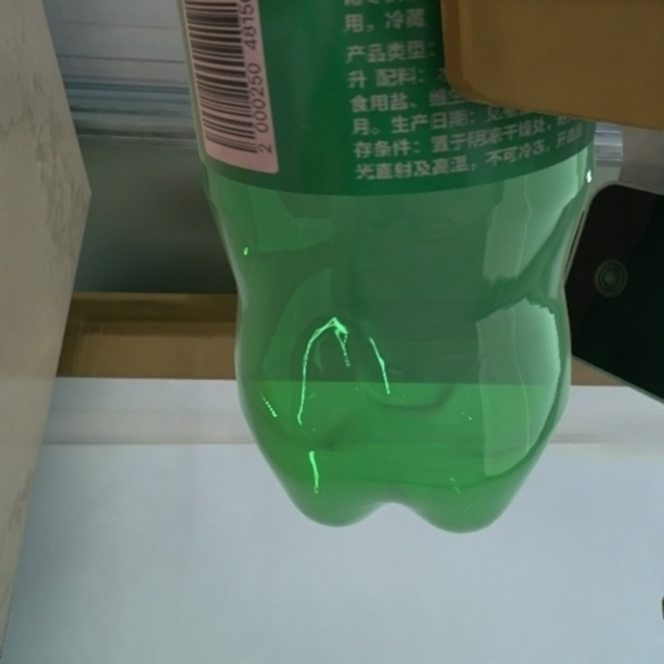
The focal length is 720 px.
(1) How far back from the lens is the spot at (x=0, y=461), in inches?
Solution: about 18.2 inches
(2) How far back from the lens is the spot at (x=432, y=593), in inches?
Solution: about 20.8 inches
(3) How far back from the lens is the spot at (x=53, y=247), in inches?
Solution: about 22.5 inches
